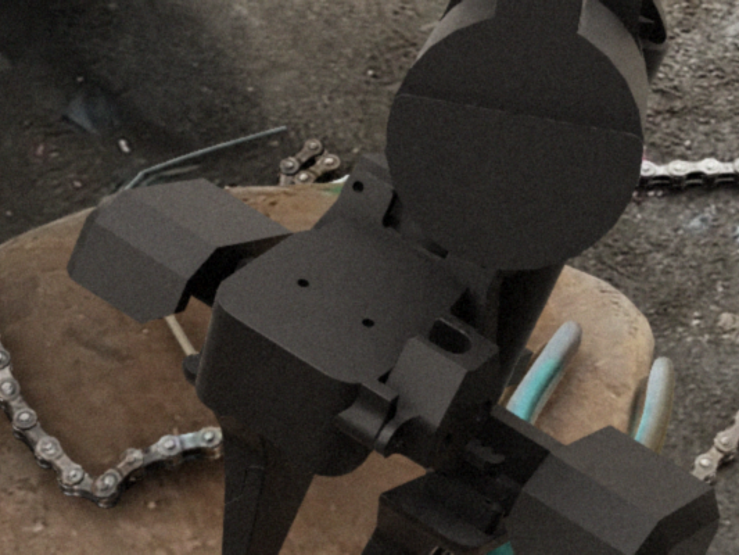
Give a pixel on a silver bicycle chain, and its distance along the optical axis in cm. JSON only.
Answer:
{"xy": [182, 453], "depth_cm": 73.8}

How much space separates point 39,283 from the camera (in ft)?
2.600

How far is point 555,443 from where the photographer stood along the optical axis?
629 millimetres

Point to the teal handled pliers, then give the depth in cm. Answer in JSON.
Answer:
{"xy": [522, 403], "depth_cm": 75.2}

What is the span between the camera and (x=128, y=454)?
2.424ft

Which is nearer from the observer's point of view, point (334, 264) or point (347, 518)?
point (334, 264)

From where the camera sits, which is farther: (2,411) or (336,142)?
(336,142)

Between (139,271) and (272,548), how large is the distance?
0.305ft

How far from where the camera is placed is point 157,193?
0.661 meters

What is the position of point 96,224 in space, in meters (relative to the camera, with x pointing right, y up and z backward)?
(-0.075, 0.015, -0.647)

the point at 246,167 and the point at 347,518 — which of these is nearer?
the point at 347,518

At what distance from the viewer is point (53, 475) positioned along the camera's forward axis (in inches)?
29.31

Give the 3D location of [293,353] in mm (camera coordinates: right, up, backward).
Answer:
(-18, -18, -561)

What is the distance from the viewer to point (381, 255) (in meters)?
0.599

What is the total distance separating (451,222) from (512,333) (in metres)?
0.099

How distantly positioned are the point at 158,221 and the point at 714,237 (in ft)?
0.991

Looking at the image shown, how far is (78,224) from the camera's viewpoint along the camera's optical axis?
2.657 feet

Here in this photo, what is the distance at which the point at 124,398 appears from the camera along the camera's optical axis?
76.4 centimetres

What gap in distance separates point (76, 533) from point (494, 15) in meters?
0.282
